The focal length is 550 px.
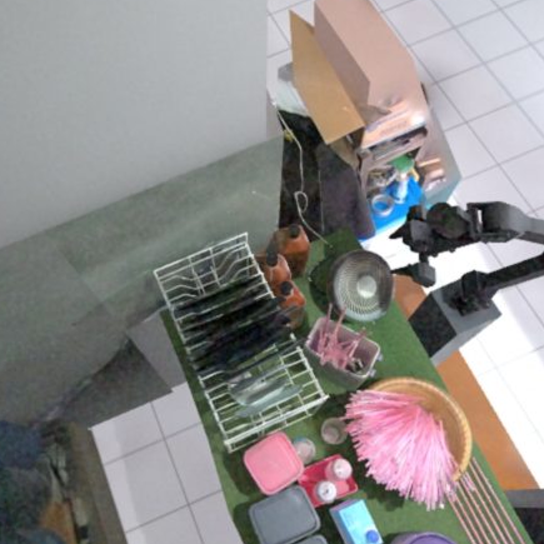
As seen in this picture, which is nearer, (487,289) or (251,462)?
(251,462)

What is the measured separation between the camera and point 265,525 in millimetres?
1296

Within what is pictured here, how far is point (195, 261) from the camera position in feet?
4.430

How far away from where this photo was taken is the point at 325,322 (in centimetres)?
143.5

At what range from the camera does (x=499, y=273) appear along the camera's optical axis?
4.731 feet

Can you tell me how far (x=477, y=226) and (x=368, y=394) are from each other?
1.481 feet

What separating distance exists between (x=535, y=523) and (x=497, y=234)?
945mm

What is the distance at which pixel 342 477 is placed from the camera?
50.04 inches

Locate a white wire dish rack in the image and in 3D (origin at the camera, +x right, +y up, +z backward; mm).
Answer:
(279, 419), at (14, -326, -1216)

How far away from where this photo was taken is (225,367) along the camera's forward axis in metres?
1.253

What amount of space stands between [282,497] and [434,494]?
341mm

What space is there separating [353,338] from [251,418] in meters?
0.333

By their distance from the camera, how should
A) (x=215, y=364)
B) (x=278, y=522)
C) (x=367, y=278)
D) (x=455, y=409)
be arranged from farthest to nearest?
(x=367, y=278)
(x=455, y=409)
(x=278, y=522)
(x=215, y=364)

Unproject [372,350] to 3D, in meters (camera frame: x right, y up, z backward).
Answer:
(0.249, -0.203, -1.440)

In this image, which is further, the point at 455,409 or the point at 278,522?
the point at 455,409

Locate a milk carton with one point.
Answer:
[353, 535]

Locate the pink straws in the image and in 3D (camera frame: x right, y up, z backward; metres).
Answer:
[337, 352], at (0.162, -0.207, -1.435)

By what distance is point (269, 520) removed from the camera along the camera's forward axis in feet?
4.266

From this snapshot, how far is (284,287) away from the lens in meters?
1.347

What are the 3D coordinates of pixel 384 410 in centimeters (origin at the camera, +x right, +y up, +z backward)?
(26.8, -33.9, -137.4)
